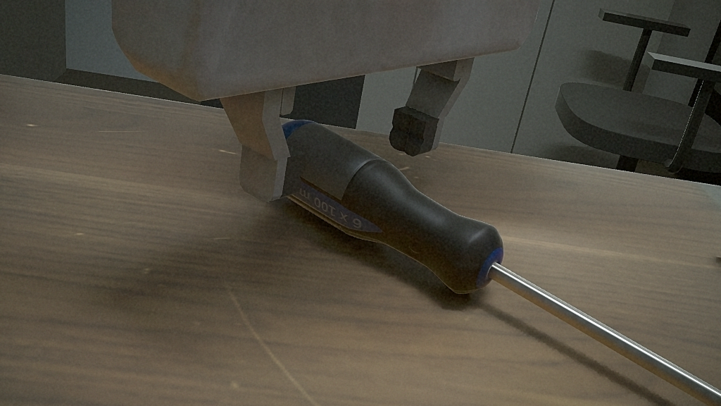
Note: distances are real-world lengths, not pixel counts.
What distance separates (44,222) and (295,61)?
0.12 metres

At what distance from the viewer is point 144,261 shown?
0.849 ft

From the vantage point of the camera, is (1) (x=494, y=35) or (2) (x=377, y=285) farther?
(1) (x=494, y=35)

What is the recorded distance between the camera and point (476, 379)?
23.0 cm

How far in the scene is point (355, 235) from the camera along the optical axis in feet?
0.95

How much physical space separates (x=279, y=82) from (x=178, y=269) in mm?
80

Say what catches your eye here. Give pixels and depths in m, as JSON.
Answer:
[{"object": "screwdriver", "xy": [382, 194], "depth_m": 0.279}]

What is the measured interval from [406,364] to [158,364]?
0.08 m

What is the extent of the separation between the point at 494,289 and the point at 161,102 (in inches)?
8.61

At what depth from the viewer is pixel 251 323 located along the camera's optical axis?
23.7 cm

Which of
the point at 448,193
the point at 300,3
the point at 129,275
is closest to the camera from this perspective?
the point at 300,3

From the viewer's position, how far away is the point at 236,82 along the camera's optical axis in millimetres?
208

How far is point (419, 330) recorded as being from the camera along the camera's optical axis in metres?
0.25

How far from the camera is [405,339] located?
24.3cm

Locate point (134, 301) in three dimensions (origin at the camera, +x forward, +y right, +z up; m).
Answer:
(0.237, -0.073, -0.032)

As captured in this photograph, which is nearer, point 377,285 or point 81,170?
point 377,285

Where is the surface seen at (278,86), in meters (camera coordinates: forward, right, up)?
(0.224, -0.025, 0.036)

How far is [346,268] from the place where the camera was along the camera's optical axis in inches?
10.92
